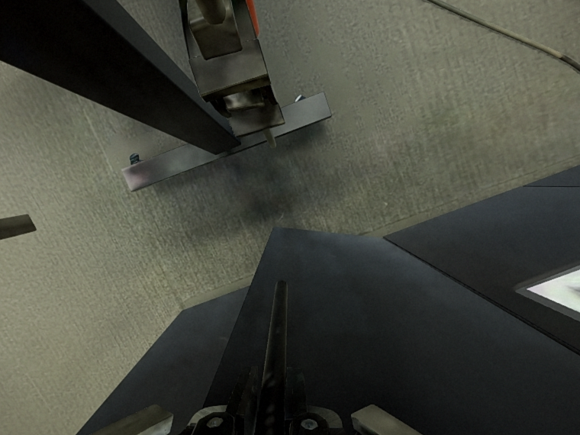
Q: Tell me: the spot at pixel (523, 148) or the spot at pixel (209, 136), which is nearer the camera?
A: the spot at pixel (209, 136)
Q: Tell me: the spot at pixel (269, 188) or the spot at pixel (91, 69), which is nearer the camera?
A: the spot at pixel (91, 69)
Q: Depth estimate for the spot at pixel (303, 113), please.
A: 684 mm
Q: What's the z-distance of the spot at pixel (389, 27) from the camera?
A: 738 mm
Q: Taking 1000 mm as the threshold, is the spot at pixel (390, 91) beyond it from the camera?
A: no
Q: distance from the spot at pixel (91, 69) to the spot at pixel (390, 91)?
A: 762 mm
